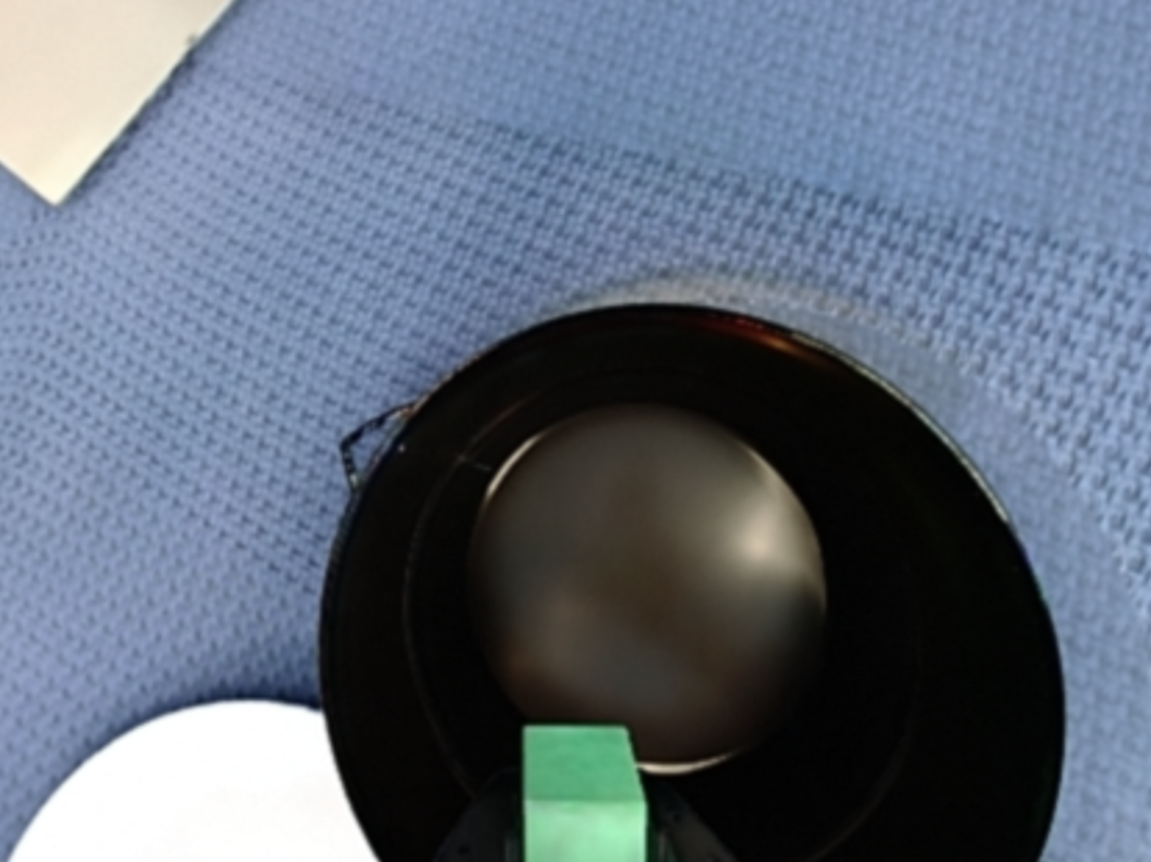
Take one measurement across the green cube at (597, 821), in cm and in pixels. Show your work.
True span ≈ 2.0 cm
Edge pixels: (525, 821), (645, 821)
Apparent span = 645 − 525 = 120 px
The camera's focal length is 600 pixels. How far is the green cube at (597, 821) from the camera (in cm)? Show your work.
Depth = focal length × true span ÷ apparent span = 600 × 2.0 ÷ 120 = 10.0 cm
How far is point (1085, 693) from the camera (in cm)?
19.5
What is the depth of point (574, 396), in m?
0.21
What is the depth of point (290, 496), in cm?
25.5
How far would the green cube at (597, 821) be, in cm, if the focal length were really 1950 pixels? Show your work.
Depth = focal length × true span ÷ apparent span = 1950 × 2.0 ÷ 120 = 32.5 cm
